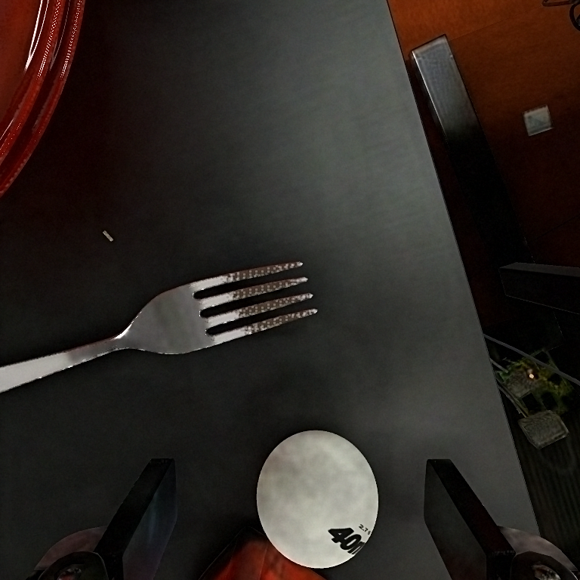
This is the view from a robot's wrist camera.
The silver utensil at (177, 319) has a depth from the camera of one hundred forty-one millimetres.
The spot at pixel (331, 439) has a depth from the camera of one hundred twenty-five millimetres.
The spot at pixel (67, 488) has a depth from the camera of one hundred fifty-three millimetres.
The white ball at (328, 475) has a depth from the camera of one hundred thirteen millimetres.
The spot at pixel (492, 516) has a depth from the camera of one hundred forty-eight millimetres.
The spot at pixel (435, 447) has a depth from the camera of one hundred forty-six millimetres.
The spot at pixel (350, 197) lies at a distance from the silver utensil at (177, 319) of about seventy-seven millimetres.
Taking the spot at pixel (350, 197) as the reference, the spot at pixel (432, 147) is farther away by six hundred ninety-five millimetres.
